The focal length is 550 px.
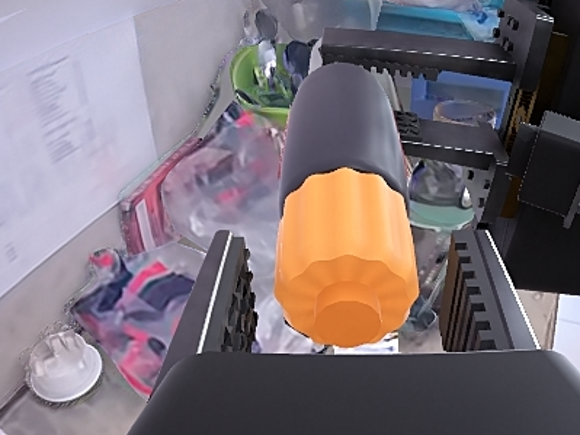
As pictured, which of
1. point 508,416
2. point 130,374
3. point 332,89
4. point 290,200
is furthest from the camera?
point 130,374

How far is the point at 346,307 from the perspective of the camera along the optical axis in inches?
3.55

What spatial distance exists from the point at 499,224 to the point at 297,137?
0.387ft

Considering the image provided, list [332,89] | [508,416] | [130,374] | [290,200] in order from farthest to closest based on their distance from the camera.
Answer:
1. [130,374]
2. [332,89]
3. [290,200]
4. [508,416]

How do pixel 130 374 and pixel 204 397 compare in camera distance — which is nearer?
pixel 204 397

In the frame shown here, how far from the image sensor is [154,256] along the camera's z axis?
0.578 m

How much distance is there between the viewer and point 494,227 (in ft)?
0.707

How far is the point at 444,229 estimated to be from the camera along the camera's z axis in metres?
0.480

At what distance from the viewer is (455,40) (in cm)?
18.4

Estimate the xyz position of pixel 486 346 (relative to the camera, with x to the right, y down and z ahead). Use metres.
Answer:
(0.029, 0.019, 0.076)

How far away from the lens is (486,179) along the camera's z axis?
0.187m

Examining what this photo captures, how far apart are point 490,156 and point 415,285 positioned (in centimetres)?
10.8

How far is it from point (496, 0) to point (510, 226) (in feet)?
1.943

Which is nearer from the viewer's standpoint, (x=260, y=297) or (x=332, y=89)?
(x=332, y=89)

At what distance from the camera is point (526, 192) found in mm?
152

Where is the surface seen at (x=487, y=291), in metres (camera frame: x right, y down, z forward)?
(0.032, 0.012, 0.084)

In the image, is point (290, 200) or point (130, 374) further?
point (130, 374)

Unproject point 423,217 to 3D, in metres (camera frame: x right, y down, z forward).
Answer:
(0.119, 0.000, 0.484)

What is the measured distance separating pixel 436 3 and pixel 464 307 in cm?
69.0

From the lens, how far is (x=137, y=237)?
0.585 m

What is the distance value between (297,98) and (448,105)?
21.58 inches

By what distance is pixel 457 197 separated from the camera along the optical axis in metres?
0.457

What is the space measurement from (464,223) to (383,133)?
379 mm
